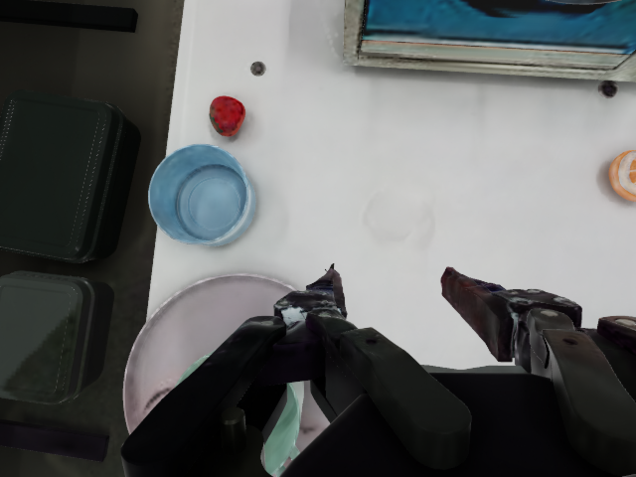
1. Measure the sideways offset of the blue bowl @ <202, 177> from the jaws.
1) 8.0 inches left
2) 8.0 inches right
1) 8.0 inches left
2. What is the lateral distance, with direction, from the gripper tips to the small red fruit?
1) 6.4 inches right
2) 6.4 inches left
2) 6.4 inches left
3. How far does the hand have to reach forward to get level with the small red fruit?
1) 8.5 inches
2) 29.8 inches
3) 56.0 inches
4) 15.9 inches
1) 8.5 inches
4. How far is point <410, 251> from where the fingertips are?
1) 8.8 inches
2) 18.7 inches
1) 8.8 inches
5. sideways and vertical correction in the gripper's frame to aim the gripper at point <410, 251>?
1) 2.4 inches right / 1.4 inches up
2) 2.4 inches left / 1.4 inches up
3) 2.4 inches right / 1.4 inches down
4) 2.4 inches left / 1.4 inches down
3) 2.4 inches right / 1.4 inches down
